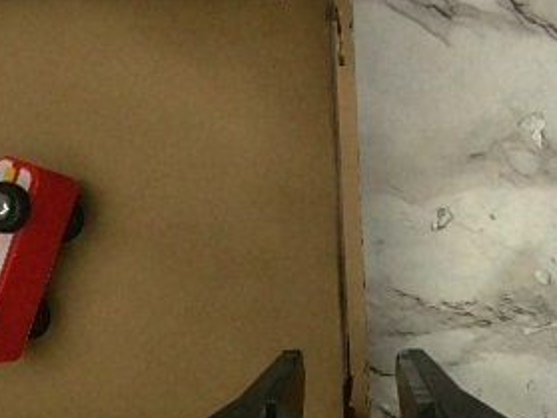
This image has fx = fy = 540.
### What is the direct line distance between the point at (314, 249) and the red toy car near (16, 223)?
0.094m

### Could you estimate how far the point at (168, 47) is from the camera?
0.212m

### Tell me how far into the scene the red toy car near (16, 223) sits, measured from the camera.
0.181m

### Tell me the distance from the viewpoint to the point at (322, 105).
0.200m

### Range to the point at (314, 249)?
0.195m

